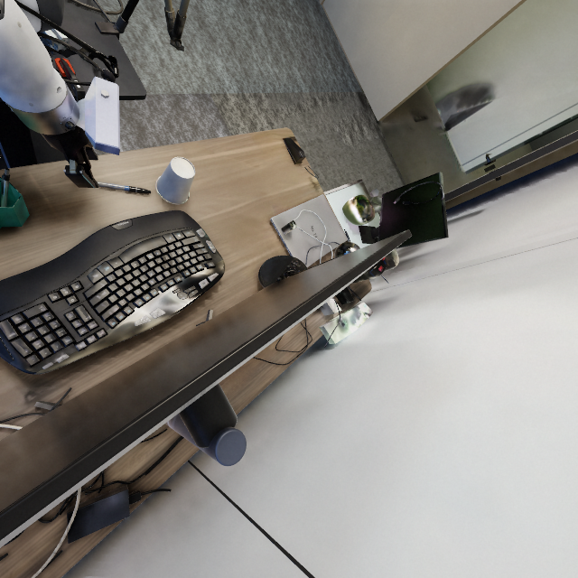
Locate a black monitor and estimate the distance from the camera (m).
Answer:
(66, 461), 0.176 m

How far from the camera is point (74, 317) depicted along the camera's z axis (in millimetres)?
553

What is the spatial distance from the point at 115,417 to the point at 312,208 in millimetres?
959

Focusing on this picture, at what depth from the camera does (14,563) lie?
474 mm

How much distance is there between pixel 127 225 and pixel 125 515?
2.008 feet

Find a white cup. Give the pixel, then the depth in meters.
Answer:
(175,181), 0.698 meters

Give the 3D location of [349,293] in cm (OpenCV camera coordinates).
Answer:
(23.2, 1.9, 106.1)

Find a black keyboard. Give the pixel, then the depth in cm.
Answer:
(132, 265), 63.9 cm

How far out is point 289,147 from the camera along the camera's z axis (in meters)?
1.072

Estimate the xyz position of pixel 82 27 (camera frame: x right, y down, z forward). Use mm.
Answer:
(-534, -677, 723)

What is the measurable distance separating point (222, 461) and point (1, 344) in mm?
455

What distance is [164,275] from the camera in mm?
664

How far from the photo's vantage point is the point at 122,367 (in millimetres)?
621

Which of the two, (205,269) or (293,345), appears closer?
(205,269)

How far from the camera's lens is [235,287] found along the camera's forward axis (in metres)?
0.823

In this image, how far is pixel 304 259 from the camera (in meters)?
0.980

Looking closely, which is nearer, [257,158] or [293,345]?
[293,345]

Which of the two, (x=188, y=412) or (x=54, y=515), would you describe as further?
(x=54, y=515)

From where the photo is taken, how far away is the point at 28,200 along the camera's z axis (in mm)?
590

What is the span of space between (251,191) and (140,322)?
55.3cm
